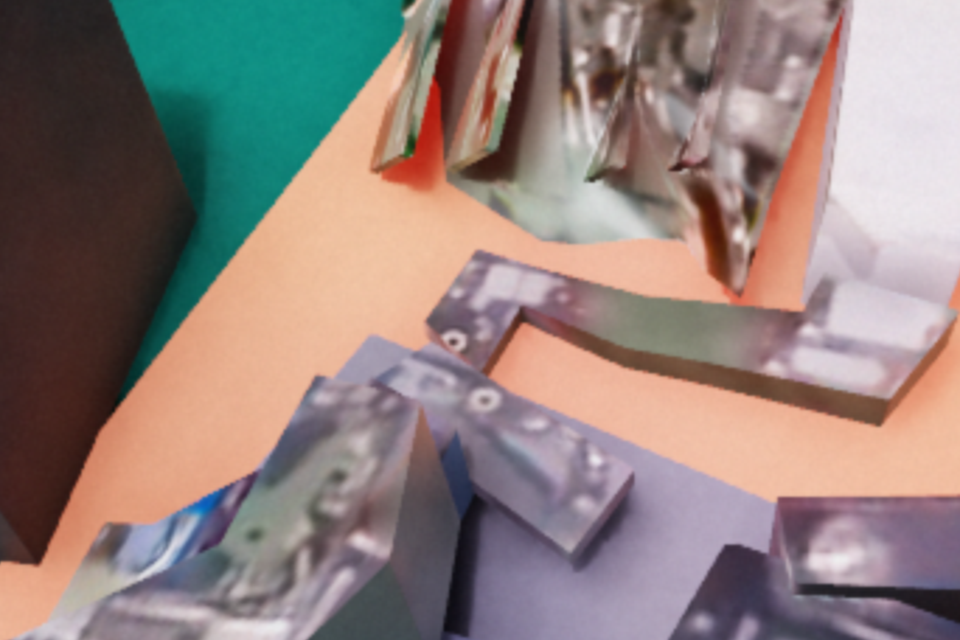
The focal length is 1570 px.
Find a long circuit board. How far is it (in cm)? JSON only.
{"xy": [823, 355], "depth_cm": 20.6}
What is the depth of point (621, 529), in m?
0.195
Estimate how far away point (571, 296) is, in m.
0.213
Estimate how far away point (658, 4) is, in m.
0.234
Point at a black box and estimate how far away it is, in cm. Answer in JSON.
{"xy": [15, 181], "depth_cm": 17.8}
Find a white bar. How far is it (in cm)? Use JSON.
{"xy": [882, 138], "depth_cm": 20.6}
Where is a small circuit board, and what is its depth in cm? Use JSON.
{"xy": [509, 450], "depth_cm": 18.9}
